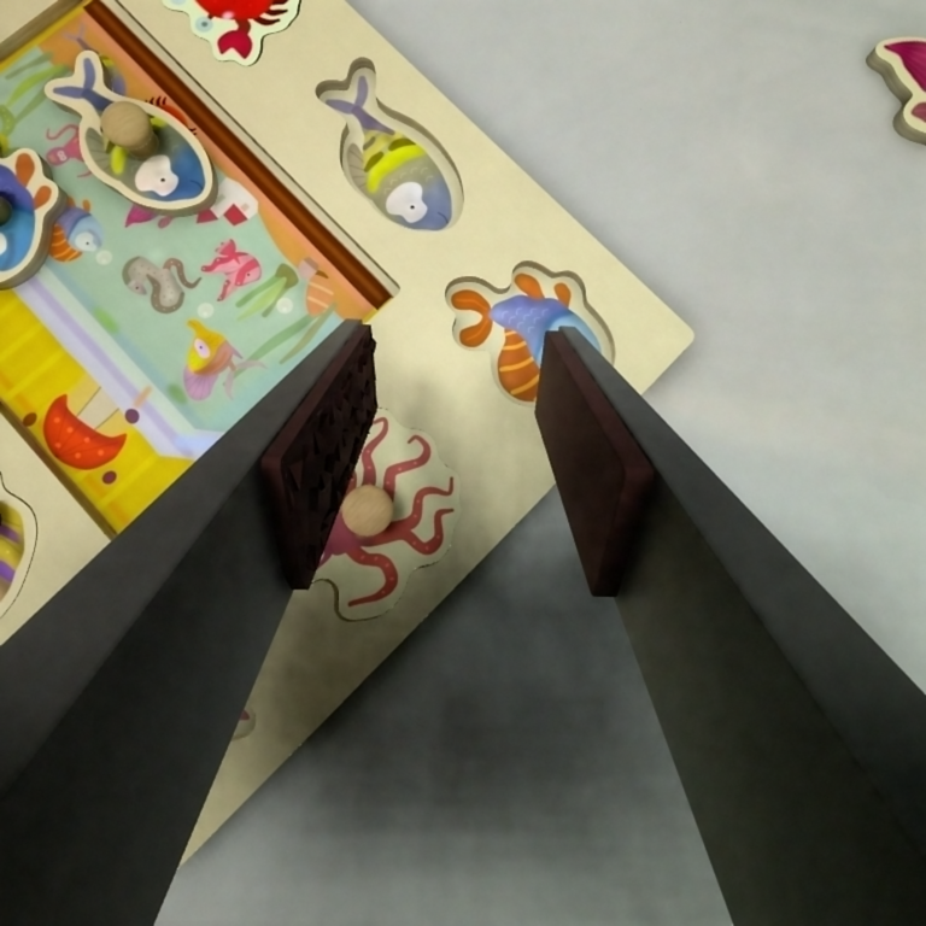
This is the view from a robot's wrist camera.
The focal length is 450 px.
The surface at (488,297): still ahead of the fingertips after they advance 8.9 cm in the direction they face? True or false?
False

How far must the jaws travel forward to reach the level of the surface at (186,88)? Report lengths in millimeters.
96 mm

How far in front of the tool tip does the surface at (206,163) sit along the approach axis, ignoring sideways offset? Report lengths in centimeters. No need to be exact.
7 cm

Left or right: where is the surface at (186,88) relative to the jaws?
Left

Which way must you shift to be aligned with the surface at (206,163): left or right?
Left

